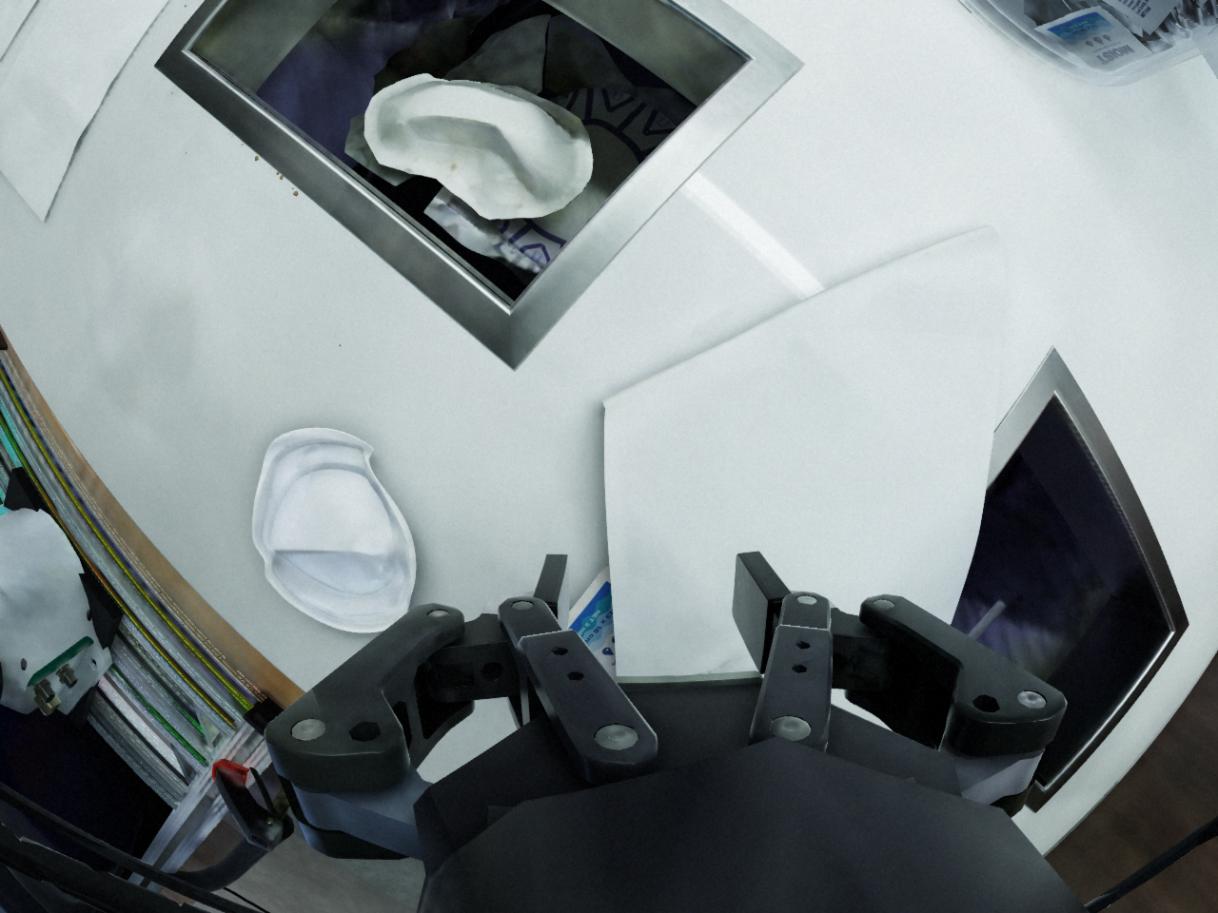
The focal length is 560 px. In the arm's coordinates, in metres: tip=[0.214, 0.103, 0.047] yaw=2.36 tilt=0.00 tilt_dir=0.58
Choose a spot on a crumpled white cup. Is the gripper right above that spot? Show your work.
Crumpled white cup: pixel (362, 533)
Spot straight below the gripper: (645, 541)
Gap right in the picture ≈ -0.117 m
Gap up in the picture ≈ 0.000 m
Picture right, in the arm's axes = (cos(yaw), sin(yaw)) = (cos(2.36), sin(2.36)) = (-0.710, 0.704)
Picture up, in the arm's axes = (-sin(yaw), cos(yaw)) = (-0.704, -0.710)
Move = gap right × picture right + gap up × picture up = -0.117 × (-0.710, 0.704) + 0.000 × (-0.704, -0.710) = (0.083, -0.082) m
Goal = tip + move = (0.214, 0.103) + (0.083, -0.082) = (0.297, 0.021) m
Distance to move = √(0.083² + (-0.082)²) = 0.117 m
Lined up (within 0.02 m)? 0.117 ≥ 0.02, so no
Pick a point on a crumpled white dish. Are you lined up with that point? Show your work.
Crumpled white dish: pixel (515, 156)
Spot straight below the gripper: (645, 541)
Gap right in the picture ≈ -0.076 m
Gap up in the picture ≈ 0.206 m
Picture right, in the arm's axes = (cos(yaw), sin(yaw)) = (cos(2.36), sin(2.36)) = (-0.710, 0.704)
Picture up, in the arm's axes = (-sin(yaw), cos(yaw)) = (-0.704, -0.710)
Move = gap right × picture right + gap up × picture up = -0.076 × (-0.710, 0.704) + 0.206 × (-0.704, -0.710) = (-0.091, -0.200) m
Goal = tip + move = (0.214, 0.103) + (-0.091, -0.200) = (0.123, -0.097) m
Distance to move = √((-0.091)² + (-0.200)²) = 0.220 m
Lined up (within 0.02 m)? 0.220 ≥ 0.02, so no
